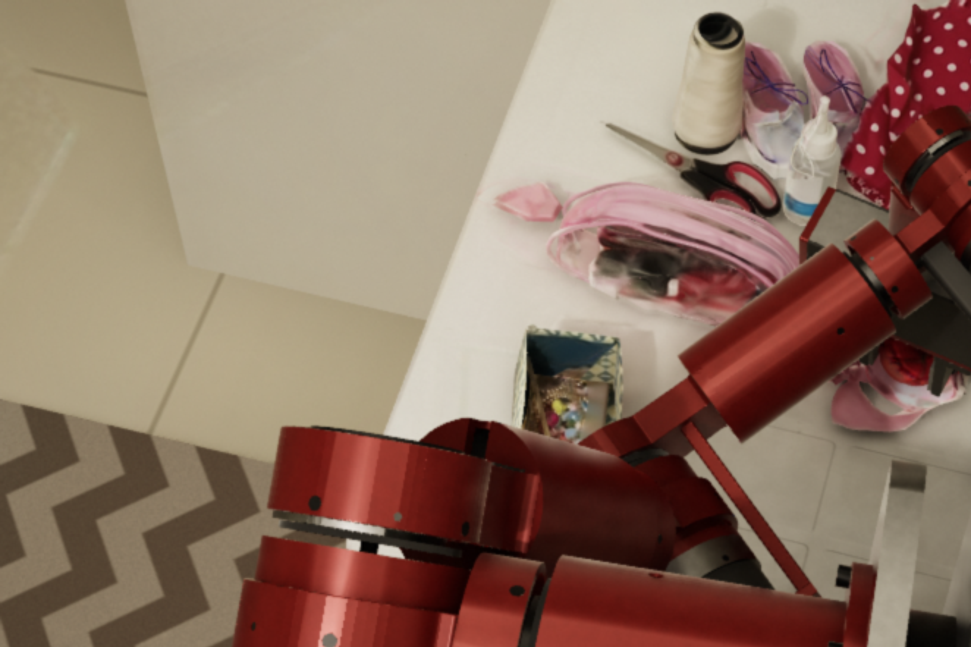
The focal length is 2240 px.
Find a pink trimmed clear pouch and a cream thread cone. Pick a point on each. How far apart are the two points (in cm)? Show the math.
Pink trimmed clear pouch: at (672, 275), depth ≈ 162.1 cm
Cream thread cone: at (723, 41), depth ≈ 166.8 cm
Gap in the image plane ≈ 18.1 cm
Depth gap = 166.8 − 162.1 = 4.7 cm
Total distance = √(gap in the image plane² + depth gap²) = √(18.1² + 4.7²) = 18.7 cm
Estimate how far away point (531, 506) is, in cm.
107.4
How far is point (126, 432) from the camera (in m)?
2.451
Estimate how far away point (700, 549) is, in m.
1.239
